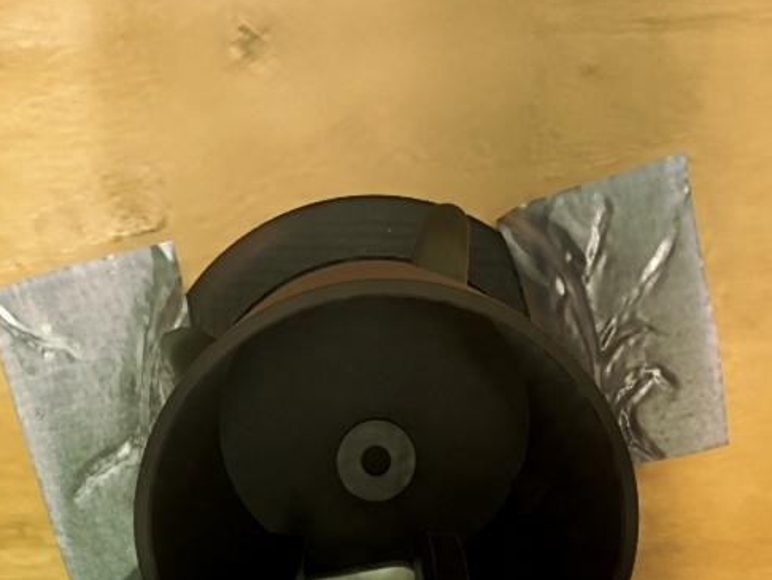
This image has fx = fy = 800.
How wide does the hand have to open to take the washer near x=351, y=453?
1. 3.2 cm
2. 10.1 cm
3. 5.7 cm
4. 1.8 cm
4
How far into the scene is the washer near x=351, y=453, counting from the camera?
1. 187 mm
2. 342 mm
1
